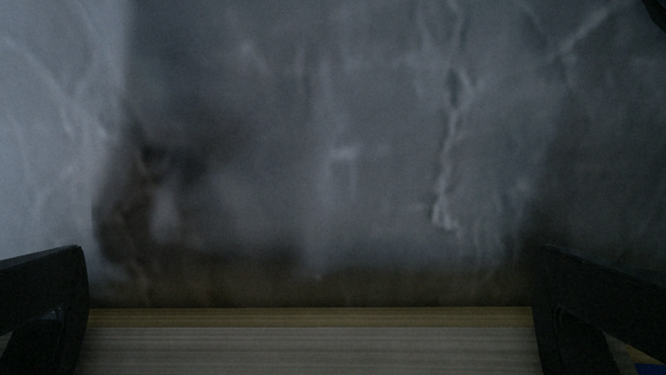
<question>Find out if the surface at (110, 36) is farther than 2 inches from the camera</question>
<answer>Yes</answer>
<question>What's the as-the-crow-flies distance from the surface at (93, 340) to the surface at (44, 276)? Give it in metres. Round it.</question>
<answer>Approximately 0.03 metres</answer>
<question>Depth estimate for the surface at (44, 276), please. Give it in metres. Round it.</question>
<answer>Approximately 0.13 metres</answer>
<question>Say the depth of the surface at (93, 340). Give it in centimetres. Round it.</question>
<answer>Approximately 15 centimetres</answer>
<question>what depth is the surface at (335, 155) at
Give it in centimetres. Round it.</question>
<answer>Approximately 15 centimetres</answer>
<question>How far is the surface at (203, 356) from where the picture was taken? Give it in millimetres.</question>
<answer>Approximately 147 millimetres</answer>
